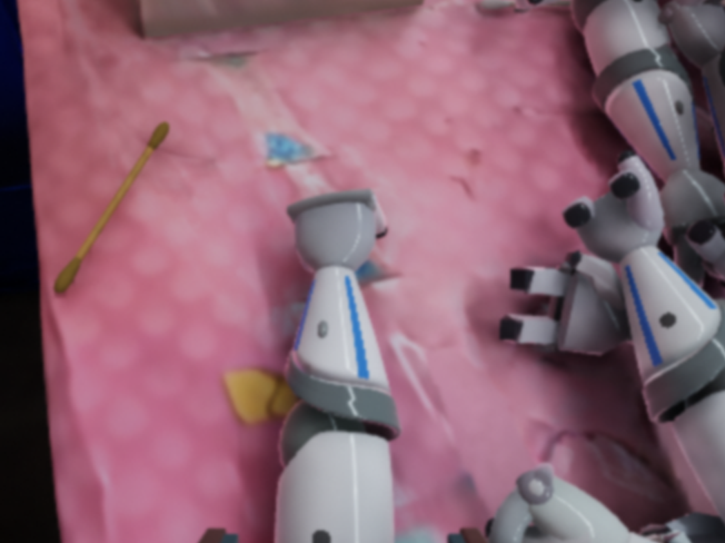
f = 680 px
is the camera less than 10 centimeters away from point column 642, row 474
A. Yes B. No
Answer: B
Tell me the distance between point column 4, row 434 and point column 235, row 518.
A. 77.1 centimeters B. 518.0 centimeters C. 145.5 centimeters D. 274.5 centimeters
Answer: A
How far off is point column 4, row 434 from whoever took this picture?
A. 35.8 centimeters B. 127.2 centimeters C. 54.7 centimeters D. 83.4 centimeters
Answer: D
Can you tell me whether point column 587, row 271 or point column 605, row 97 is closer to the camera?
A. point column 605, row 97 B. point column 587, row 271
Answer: B
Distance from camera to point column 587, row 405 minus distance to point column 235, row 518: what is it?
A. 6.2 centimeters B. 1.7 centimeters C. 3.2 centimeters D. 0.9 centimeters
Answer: C
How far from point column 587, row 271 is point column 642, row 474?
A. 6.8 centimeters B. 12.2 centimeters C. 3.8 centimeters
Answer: A
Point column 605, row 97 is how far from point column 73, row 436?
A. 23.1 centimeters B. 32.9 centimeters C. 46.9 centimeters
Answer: A
